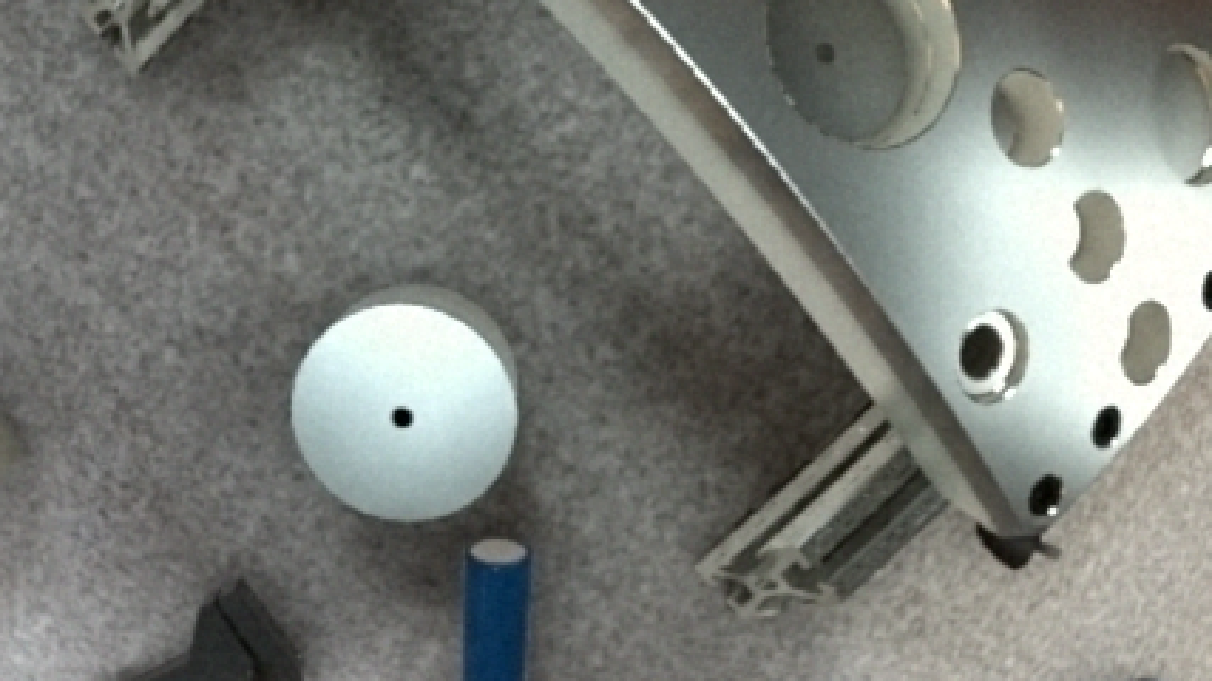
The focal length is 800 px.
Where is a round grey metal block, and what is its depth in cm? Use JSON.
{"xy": [390, 378], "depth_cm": 16.7}
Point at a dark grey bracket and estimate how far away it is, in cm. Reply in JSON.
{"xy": [242, 634], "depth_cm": 20.0}
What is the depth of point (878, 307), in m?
0.132
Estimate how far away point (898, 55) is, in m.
0.141
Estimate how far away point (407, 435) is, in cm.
16.9
